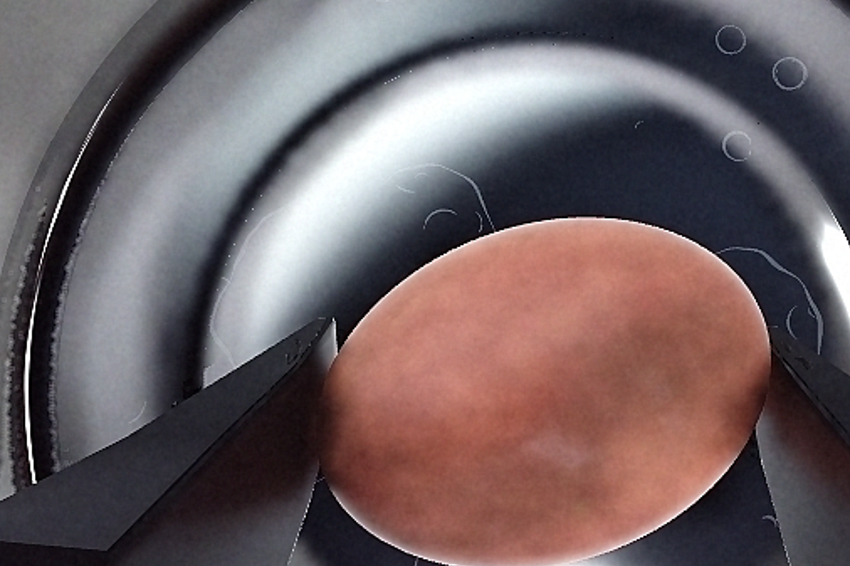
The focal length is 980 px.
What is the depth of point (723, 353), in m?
0.11
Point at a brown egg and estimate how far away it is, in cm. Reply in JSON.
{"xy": [467, 397], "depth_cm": 10.6}
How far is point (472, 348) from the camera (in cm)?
10.7
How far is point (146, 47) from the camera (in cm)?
18.4
